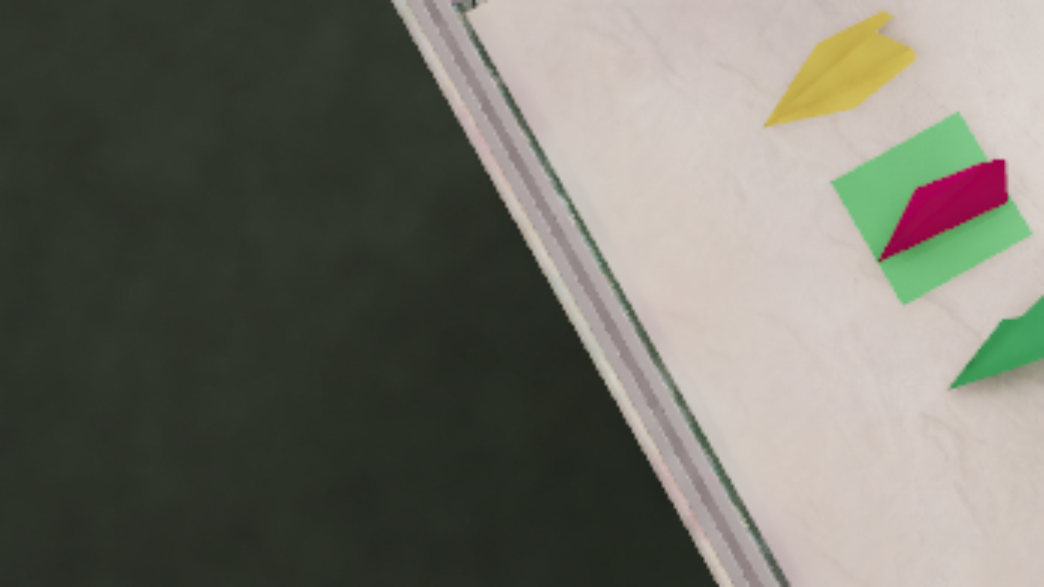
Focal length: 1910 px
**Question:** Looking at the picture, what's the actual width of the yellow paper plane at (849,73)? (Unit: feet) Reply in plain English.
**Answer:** The width of the yellow paper plane at (849,73) is 0.3 feet.

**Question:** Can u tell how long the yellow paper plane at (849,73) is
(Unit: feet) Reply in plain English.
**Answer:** The span of the yellow paper plane at (849,73) along its longest direction is 0.6 feet.

